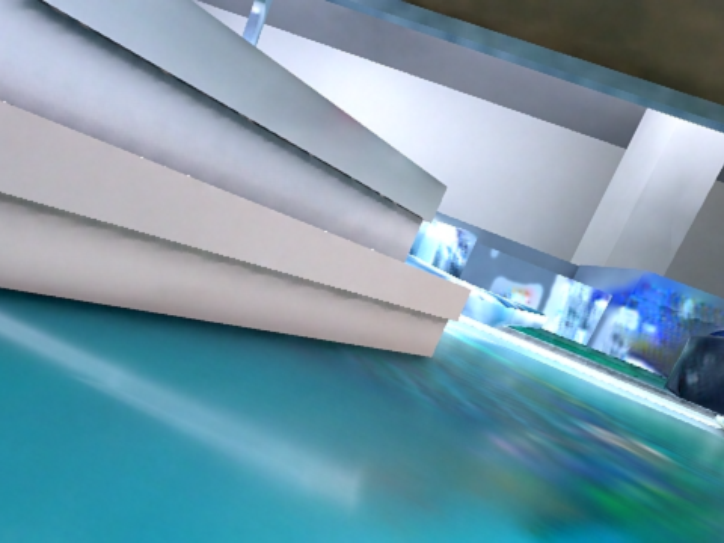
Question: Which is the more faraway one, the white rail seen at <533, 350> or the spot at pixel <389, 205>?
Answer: the white rail seen at <533, 350>

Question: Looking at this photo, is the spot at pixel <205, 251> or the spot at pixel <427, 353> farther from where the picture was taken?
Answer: the spot at pixel <427, 353>

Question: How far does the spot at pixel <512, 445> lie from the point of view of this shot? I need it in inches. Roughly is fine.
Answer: ~3 inches

